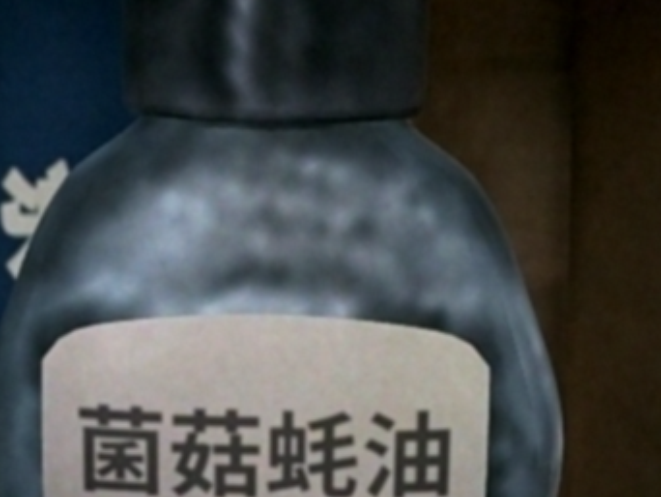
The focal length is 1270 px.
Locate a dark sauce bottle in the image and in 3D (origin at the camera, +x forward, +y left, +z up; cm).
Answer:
[269,366], at (12.9, 0.6, -1.2)

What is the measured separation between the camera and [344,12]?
129 millimetres

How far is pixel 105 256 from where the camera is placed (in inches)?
5.12

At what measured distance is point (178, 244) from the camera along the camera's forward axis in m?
0.129

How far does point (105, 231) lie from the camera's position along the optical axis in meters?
0.131

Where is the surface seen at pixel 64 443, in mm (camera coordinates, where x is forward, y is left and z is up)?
(132, 28, -21)

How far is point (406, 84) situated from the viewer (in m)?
0.136

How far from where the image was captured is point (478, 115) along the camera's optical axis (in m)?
0.213

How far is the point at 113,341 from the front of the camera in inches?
5.12

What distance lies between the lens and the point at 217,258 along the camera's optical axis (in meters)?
0.129
